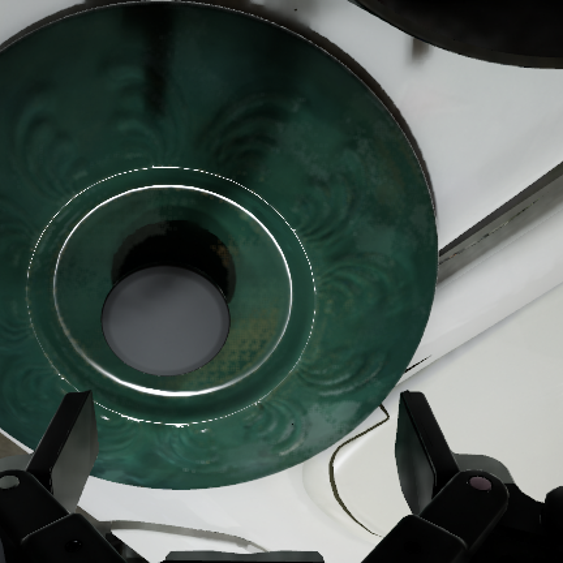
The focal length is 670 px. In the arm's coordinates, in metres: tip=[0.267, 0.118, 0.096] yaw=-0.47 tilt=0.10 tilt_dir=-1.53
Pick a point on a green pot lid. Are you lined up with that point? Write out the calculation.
Green pot lid: at (132, 183)
Going straight down, the gripper lands at: (236, 258)
Offset right in the picture ≈ -0.042 m
Offset up in the picture ≈ 0.035 m
Picture right, in the arm's axes = (cos(yaw), sin(yaw)) = (cos(-0.47), sin(-0.47)) = (0.892, -0.453)
Picture up, in the arm's axes = (-sin(yaw), cos(yaw)) = (0.453, 0.892)
Move = offset right * picture right + offset up * picture up = -0.042 * (0.892, -0.453) + 0.035 * (0.453, 0.892) = (-0.022, 0.050) m
Goal = tip + move = (0.267, 0.118) + (-0.022, 0.050) = (0.245, 0.168) m
Distance to move = sqrt((-0.022)^2 + 0.050^2) = 0.055 m
Lined up (within 0.02 m)? 0.055 >= 0.02, so no
